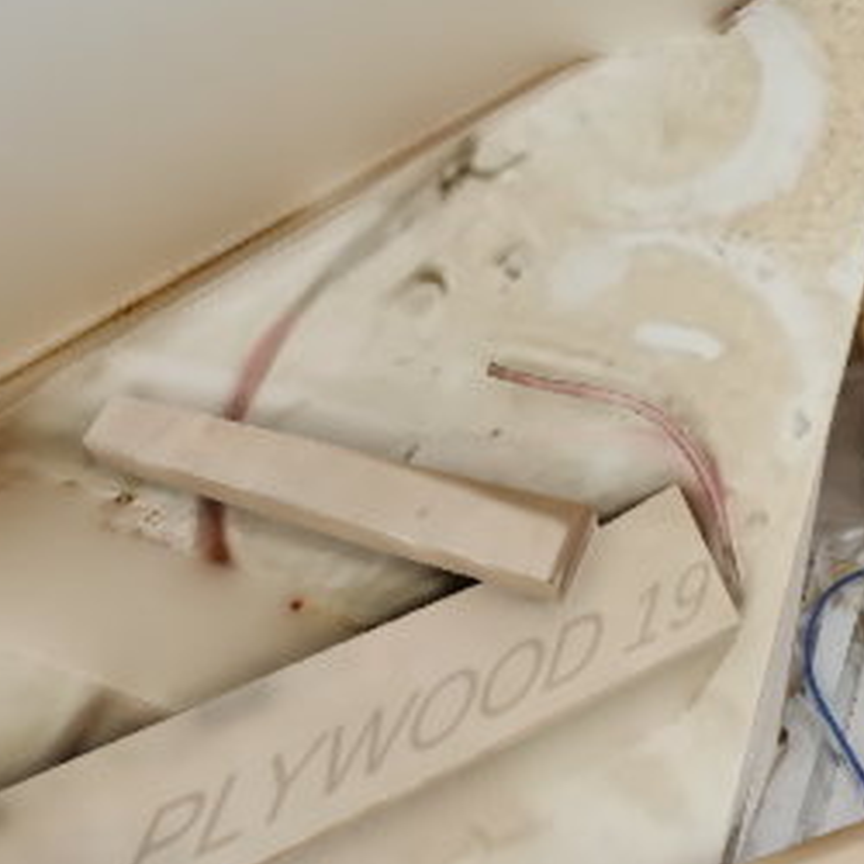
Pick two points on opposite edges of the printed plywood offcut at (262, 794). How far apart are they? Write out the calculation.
Actual size ≈ 5.2 cm
Edge pixels: (215, 698), (291, 853)
Size in pixels = √((291 - 215)² + (853 - 698)²) = 173 px
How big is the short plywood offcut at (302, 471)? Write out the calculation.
Actual size ≈ 16.4 cm
Edge pixels: (100, 411), (583, 556)
Size in pixels = √((583 - 100)² + (556 - 411)²) = 504 px
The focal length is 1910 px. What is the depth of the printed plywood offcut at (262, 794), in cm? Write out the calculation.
Distance from the camera = focal length · actual size / size in pixels = 1910 · 5.2 / 173 = 57.4 cm
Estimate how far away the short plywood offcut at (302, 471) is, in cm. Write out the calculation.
Distance from the camera = focal length · actual size / size in pixels = 1910 · 16.4 / 504 = 62.2 cm
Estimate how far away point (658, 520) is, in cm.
60.2
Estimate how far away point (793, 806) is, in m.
1.836
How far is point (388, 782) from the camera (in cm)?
57.4
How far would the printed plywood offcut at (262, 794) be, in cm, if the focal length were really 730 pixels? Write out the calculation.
Distance from the camera = focal length · actual size / size in pixels = 730 · 5.2 / 173 = 21.9 cm
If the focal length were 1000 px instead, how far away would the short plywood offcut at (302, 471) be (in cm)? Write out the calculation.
Distance from the camera = focal length · actual size / size in pixels = 1000 · 16.4 / 504 = 32.5 cm
